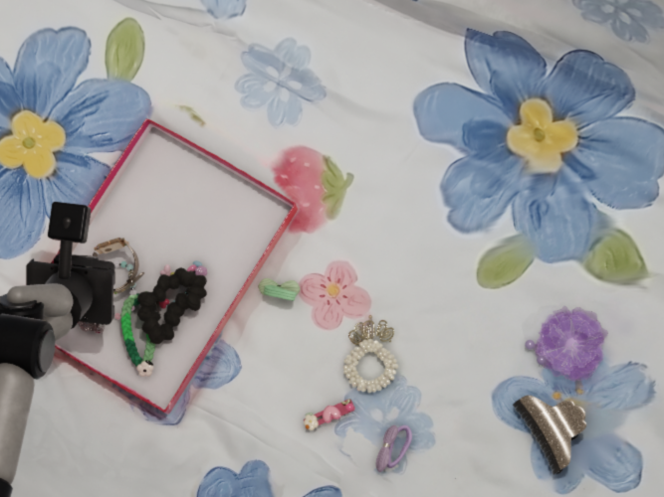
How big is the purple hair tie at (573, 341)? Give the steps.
Real span ≈ 8.1 cm
Edge pixels: (549, 369), (597, 315)
Apparent span = √((597 − 549)² + (369 − 315)²) = 72 px
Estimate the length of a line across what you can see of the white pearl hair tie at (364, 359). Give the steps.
Real span ≈ 5.4 cm
Edge pixels: (343, 372), (383, 348)
Apparent span = √((383 − 343)² + (372 − 348)²) = 47 px
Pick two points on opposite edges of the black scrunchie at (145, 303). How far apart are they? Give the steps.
Real span ≈ 9.0 cm
Edge pixels: (143, 330), (194, 273)
Apparent span = √((194 − 143)² + (330 − 273)²) = 76 px
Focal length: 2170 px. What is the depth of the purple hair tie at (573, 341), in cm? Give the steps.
Depth = focal length × real span ÷ apparent span = 2170 × 8.1 ÷ 72 = 244.1 cm
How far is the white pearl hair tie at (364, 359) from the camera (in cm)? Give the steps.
Depth = focal length × real span ÷ apparent span = 2170 × 5.4 ÷ 47 = 249.3 cm
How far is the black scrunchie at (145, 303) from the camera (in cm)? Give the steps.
Depth = focal length × real span ÷ apparent span = 2170 × 9.0 ÷ 76 = 257.0 cm
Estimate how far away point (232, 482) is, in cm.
248.3
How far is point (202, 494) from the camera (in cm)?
247.9
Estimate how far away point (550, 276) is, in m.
2.464
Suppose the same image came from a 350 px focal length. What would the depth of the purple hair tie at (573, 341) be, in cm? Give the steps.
Depth = focal length × real span ÷ apparent span = 350 × 8.1 ÷ 72 = 39.4 cm
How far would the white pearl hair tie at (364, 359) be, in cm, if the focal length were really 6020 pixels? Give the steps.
Depth = focal length × real span ÷ apparent span = 6020 × 5.4 ÷ 47 = 691.7 cm
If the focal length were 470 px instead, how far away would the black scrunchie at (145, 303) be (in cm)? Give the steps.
Depth = focal length × real span ÷ apparent span = 470 × 9.0 ÷ 76 = 55.7 cm
